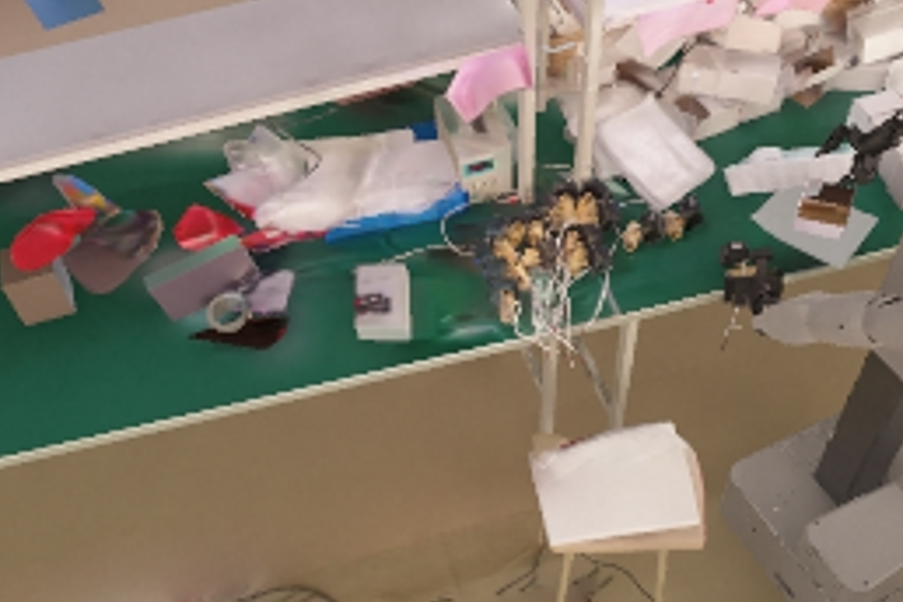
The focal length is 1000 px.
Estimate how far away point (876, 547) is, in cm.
235.2
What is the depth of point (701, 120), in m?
2.658
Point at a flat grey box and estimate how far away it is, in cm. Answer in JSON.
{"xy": [232, 264], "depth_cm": 234.1}
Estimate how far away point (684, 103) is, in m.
2.638
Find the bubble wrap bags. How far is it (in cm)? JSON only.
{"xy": [635, 134], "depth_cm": 250.1}
